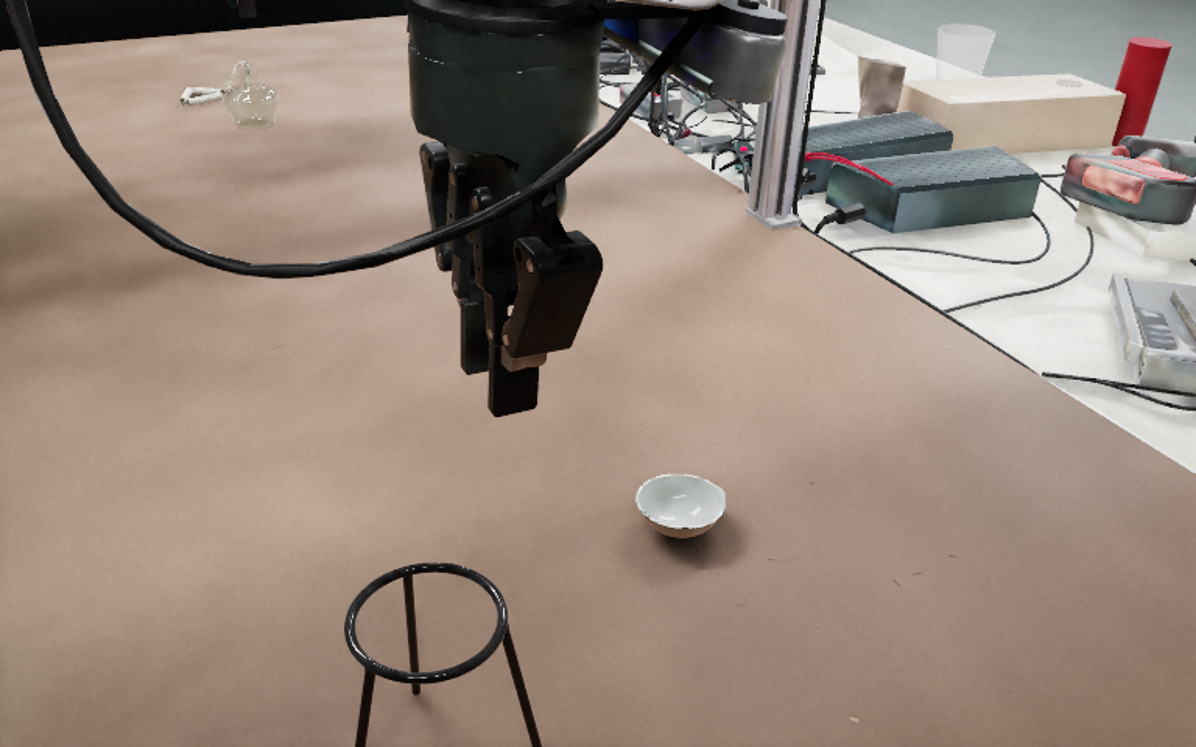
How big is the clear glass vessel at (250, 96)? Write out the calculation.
True span ≈ 9.6 cm
Edges: (250, 62), (250, 130)
Span in the image = 130 - 62 = 68 px
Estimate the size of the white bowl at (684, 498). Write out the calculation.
True span ≈ 6.5 cm
Edges: (638, 506), (725, 506)
Span in the image = 725 - 638 = 87 px
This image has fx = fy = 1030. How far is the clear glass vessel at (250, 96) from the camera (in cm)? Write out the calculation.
Depth = focal length * true span / span in the image = 1030 * 9.6 / 68 = 145.4 cm
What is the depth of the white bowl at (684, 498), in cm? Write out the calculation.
Depth = focal length * true span / span in the image = 1030 * 6.5 / 87 = 77.0 cm
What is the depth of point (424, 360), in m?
0.99
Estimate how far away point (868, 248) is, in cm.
122.8
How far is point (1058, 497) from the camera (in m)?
0.83
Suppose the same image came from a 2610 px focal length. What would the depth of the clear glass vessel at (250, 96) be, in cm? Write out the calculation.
Depth = focal length * true span / span in the image = 2610 * 9.6 / 68 = 368.5 cm
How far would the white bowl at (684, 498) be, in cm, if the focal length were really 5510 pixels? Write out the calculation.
Depth = focal length * true span / span in the image = 5510 * 6.5 / 87 = 411.7 cm
